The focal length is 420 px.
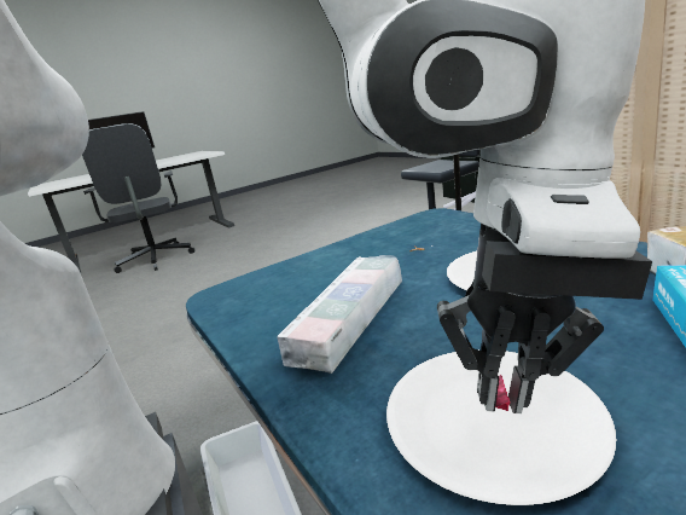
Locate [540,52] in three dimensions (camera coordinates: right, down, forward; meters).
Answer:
(0.109, -0.113, 0.231)

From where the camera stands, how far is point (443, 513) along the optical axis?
344 millimetres

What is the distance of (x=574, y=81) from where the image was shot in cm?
24.9

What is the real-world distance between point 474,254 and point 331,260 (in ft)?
0.98

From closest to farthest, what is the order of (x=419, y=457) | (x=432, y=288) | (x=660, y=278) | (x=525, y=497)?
(x=525, y=497)
(x=419, y=457)
(x=660, y=278)
(x=432, y=288)

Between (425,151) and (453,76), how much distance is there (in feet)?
0.15

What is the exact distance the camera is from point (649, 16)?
104.9 cm

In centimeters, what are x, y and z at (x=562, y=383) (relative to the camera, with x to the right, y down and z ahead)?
(22.9, 13.1, 44.2)

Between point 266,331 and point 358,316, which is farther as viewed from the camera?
point 266,331

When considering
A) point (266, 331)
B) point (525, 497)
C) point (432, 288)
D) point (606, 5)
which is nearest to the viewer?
point (606, 5)

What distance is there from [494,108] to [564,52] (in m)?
0.06

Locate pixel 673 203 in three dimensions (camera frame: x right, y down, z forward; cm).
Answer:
(89.6, -14.6, 114.3)

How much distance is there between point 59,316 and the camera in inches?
12.24

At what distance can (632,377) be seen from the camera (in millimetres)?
450

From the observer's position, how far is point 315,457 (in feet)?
1.37

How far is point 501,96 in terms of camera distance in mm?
238

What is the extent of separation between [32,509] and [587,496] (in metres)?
0.42

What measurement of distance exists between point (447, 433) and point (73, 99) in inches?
17.92

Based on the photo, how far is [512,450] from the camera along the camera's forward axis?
0.39 metres

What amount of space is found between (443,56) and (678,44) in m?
1.17

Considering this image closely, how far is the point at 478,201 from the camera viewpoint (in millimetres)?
316

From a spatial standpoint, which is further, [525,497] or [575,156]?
[525,497]
